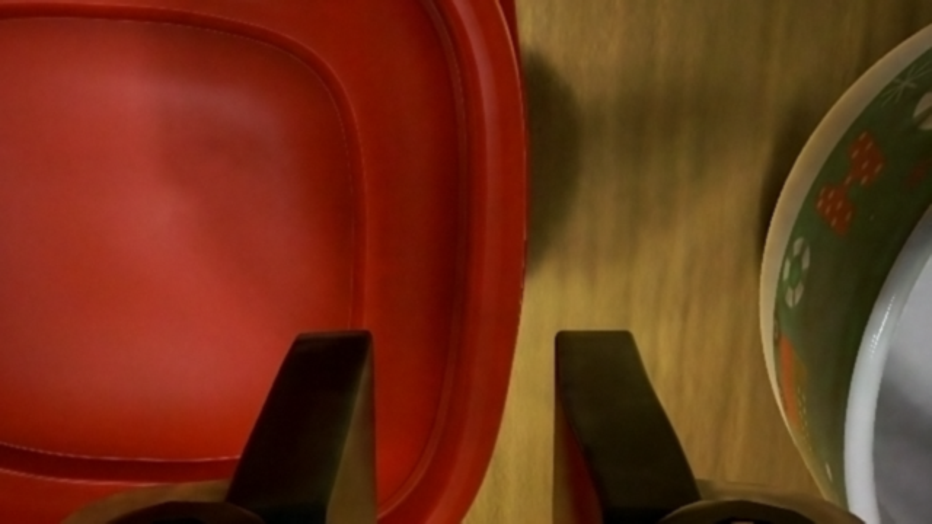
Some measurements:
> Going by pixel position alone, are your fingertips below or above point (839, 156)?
below
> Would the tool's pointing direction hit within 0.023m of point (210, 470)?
no
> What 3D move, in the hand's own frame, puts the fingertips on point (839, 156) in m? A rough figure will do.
0.06m to the right, 0.01m up and 0.08m forward
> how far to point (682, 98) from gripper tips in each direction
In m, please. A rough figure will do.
0.05m to the right, 0.02m up and 0.13m forward
